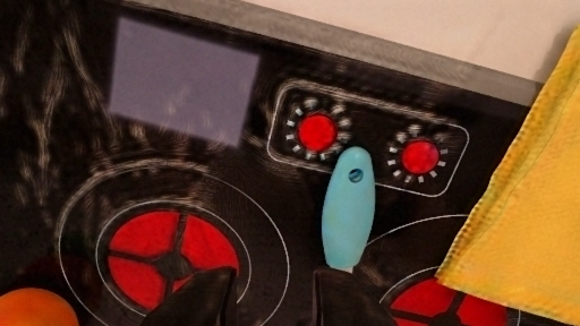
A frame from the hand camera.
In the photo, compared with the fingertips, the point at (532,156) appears higher.
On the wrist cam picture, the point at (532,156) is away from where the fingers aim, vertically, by 37 mm up.
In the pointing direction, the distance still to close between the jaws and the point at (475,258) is 39 mm.
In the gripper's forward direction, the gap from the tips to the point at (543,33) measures 29 mm.
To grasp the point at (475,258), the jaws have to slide right.
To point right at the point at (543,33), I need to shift 84 mm to the right and 76 mm up.
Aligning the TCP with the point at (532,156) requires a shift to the right.
